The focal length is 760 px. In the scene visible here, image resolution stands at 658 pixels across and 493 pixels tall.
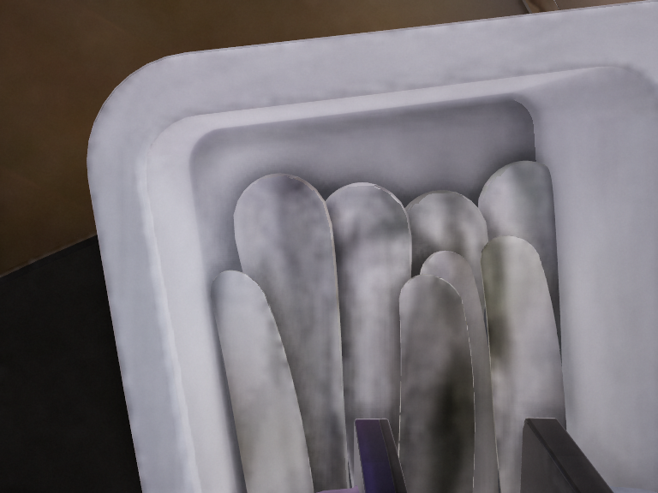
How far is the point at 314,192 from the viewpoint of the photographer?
16.0 centimetres

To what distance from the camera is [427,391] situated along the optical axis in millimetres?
165

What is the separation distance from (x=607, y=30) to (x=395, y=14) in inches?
31.12

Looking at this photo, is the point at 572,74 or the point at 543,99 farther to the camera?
the point at 543,99

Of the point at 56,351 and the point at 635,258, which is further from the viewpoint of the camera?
the point at 56,351

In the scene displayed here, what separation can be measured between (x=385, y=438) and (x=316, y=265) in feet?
0.12

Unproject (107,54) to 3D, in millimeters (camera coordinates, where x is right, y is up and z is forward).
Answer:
(-247, 215, 853)

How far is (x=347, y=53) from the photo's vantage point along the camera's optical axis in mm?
123

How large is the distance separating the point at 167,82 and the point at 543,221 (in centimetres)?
9.1

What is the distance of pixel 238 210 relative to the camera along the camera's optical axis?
0.532ft

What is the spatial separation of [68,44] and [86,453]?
2.488 feet

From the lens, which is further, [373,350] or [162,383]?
[373,350]

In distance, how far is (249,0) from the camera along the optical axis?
860mm

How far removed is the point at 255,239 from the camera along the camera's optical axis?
162 millimetres

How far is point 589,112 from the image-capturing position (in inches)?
5.92

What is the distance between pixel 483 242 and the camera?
16.9cm

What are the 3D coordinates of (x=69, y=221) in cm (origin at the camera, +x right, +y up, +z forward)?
(-29.9, 2.9, 88.1)
